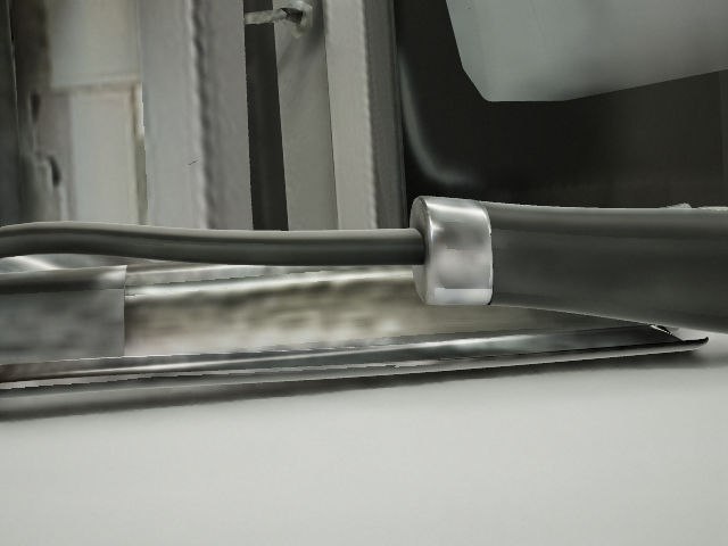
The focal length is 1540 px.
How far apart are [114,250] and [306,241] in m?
0.034

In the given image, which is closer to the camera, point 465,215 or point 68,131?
point 465,215

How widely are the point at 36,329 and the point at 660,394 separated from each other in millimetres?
123

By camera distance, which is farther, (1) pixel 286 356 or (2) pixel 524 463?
(1) pixel 286 356

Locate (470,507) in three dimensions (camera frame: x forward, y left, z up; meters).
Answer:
(0.192, -0.013, -0.029)

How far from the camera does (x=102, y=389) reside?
27.3 centimetres

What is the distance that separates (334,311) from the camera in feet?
1.018

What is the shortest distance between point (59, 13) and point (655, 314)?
1.786 ft

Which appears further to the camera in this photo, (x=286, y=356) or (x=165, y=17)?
(x=165, y=17)

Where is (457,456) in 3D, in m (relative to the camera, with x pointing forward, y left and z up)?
(0.221, -0.014, -0.026)

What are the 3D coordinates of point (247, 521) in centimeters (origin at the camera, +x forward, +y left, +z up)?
(19.2, 1.5, -3.1)

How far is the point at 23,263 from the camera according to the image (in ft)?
1.136

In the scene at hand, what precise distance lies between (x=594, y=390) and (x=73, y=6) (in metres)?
0.546

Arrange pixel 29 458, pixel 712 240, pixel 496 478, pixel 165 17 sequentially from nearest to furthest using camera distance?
1. pixel 496 478
2. pixel 29 458
3. pixel 712 240
4. pixel 165 17

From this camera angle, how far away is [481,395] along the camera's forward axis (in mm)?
268

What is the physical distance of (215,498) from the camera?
0.205 metres

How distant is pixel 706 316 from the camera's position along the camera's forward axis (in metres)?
0.277

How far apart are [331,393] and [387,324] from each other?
0.119 feet

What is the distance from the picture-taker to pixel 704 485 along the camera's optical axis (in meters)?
0.196

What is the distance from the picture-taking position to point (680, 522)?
179mm

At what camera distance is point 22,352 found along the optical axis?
0.304 meters

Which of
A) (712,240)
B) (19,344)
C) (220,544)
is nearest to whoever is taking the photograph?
(220,544)

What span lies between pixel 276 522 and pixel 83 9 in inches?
23.58
